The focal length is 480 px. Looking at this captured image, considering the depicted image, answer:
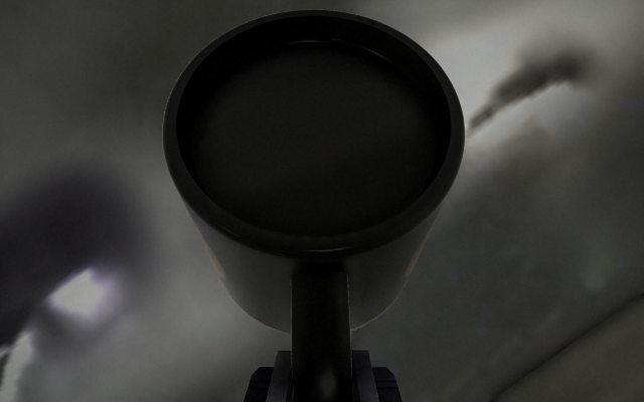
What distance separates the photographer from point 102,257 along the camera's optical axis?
0.806 feet

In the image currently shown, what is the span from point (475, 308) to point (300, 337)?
142 millimetres

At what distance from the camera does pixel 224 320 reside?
244 mm

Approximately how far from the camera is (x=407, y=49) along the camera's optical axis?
149 mm

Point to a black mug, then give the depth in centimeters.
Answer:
(311, 131), 14.4 centimeters

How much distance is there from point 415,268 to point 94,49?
201 mm

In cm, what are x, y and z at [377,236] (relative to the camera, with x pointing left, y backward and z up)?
(-1.4, -11.8, -0.9)

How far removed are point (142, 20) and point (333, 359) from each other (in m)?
0.206

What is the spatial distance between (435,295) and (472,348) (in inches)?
1.27

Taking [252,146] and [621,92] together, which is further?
[621,92]

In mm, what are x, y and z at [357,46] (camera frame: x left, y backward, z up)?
(-12, -160, 52)

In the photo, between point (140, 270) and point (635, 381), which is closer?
point (635, 381)

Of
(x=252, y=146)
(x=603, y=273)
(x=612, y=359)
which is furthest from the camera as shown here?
(x=603, y=273)

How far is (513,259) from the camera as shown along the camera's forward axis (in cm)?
24.1

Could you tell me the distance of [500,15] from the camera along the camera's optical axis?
9.58 inches

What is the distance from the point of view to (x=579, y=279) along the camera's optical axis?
0.788 ft

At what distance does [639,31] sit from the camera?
9.52 inches

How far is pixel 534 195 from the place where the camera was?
9.50 inches
